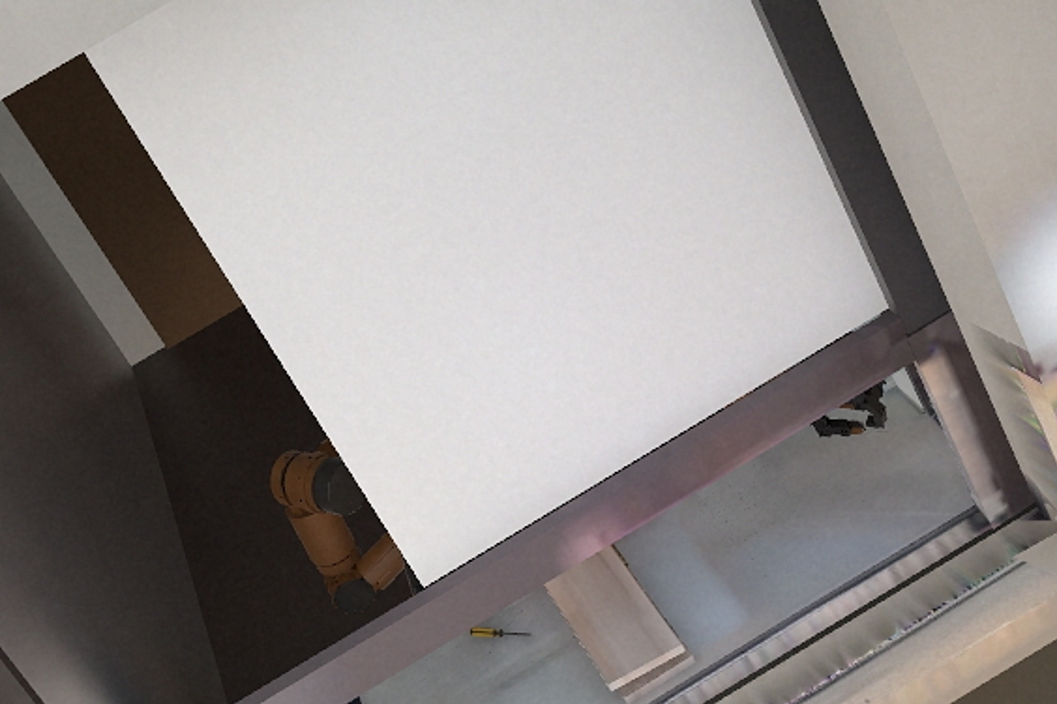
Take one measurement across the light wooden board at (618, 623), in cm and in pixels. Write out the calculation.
True size ≈ 17.3 cm
Edges: (582, 646), (654, 601)
Size in pixels = √((654 - 582)² + (646 - 601)²) = 85 px
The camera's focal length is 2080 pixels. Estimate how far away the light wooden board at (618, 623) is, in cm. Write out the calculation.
Distance from the camera = focal length · true size / size in pixels = 2080 · 17.3 / 85 = 423.3 cm
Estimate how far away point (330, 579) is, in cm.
468.9
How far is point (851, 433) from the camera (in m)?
4.370
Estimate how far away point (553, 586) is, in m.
4.447
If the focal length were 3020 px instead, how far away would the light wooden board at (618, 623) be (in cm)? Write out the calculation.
Distance from the camera = focal length · true size / size in pixels = 3020 · 17.3 / 85 = 614.7 cm
